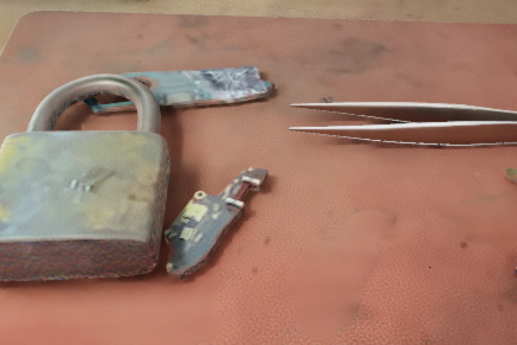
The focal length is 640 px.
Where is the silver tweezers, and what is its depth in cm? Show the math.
Location: (478, 119)
Edges: (476, 144), (478, 106)
Apparent span = √((478 - 476)² + (144 - 106)²) = 38 px
Physical span ≈ 1.2 cm
Distance = focal length · physical span / apparent span = 640 · 1.2 / 38 = 20.2 cm
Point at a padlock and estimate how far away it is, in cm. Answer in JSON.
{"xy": [36, 178], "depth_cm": 16.7}
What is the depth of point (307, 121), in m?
0.213
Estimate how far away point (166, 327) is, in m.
0.161
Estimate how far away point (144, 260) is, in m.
0.164
